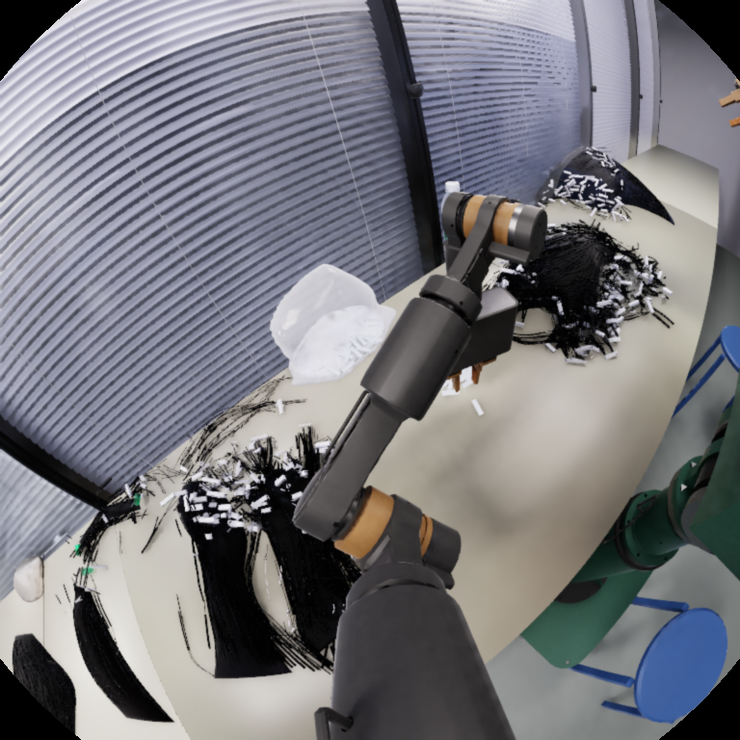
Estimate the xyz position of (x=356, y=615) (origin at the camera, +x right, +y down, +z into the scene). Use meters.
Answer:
(-0.006, 0.122, 0.129)

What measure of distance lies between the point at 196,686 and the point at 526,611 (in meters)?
0.526

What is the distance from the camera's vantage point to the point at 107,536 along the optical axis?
0.495 meters

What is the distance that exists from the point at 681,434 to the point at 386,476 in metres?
1.468

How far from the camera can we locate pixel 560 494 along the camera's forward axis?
39.5cm

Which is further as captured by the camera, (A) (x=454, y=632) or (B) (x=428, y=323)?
(B) (x=428, y=323)

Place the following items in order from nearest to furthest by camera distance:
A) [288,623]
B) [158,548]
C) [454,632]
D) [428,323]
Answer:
1. [454,632]
2. [428,323]
3. [288,623]
4. [158,548]

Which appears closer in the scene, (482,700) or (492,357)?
(482,700)

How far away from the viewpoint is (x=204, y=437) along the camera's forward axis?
60.6cm

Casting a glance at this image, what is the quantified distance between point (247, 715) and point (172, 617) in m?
0.216

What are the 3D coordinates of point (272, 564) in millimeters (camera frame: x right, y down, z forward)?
(-152, 302, 425)

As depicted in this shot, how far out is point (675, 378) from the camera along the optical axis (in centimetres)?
43.8

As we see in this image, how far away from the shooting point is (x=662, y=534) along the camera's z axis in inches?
10.97

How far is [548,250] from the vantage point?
2.110 feet

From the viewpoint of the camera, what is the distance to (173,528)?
19.32 inches

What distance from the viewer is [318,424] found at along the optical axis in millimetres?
579

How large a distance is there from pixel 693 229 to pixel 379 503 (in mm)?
1487
